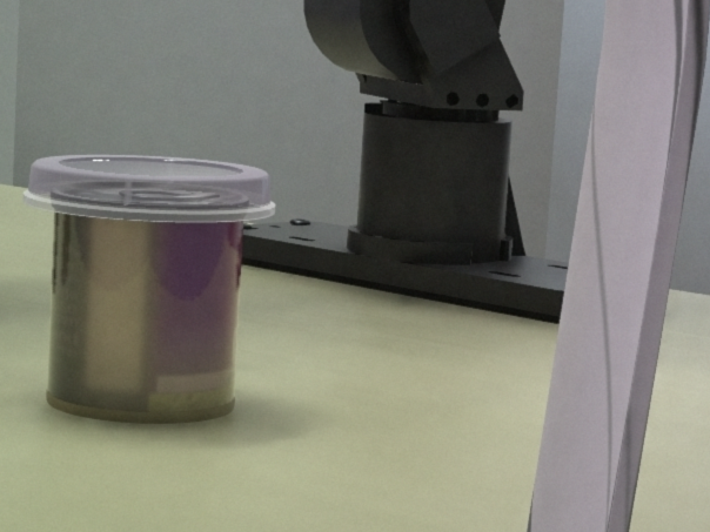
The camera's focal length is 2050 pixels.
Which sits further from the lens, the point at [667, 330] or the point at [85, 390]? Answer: The point at [667, 330]
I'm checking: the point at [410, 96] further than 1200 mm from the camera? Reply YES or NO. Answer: NO
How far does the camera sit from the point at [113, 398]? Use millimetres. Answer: 574 mm
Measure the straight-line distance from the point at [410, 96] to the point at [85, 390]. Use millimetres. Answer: 302 mm
